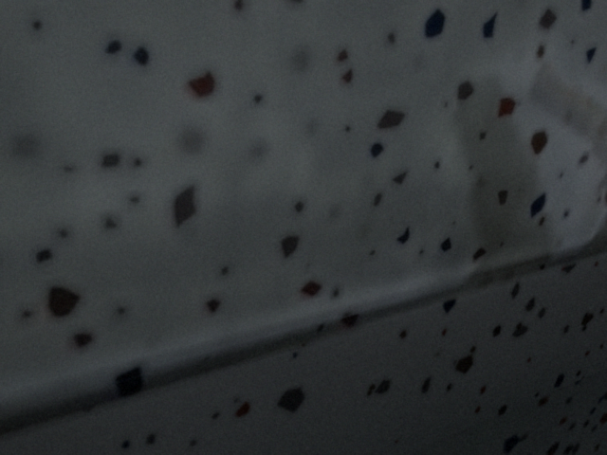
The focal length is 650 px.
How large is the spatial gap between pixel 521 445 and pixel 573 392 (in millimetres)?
85

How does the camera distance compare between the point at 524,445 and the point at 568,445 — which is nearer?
the point at 524,445

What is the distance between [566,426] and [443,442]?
218 mm

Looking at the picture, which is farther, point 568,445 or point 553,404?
point 568,445

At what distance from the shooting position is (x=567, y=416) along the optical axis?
0.732 metres

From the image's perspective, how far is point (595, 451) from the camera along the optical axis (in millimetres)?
814

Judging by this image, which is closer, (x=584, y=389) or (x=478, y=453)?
(x=478, y=453)

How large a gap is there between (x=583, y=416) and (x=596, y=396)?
27 mm

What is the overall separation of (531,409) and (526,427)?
0.92 inches

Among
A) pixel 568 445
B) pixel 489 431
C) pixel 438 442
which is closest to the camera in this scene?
pixel 438 442

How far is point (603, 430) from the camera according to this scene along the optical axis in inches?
31.69

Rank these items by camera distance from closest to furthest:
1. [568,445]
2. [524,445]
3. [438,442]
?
[438,442] → [524,445] → [568,445]

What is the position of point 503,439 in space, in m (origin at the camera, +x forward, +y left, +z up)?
(0.667, -0.204, -0.216)

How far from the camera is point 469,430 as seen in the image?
2.046 feet

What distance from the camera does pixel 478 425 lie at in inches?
24.75

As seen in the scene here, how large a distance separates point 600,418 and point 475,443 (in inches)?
9.48

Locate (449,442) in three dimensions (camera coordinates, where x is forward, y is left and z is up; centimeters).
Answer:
(61.0, -13.6, -20.0)

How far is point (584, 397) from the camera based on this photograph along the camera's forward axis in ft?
2.423

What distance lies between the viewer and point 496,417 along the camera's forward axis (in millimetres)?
643

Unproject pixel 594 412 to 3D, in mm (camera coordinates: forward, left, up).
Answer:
(769, -342, -218)

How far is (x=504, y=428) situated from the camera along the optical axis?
0.660 meters

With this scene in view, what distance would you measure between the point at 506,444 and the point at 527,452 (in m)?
0.052

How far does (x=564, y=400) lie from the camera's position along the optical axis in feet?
2.339
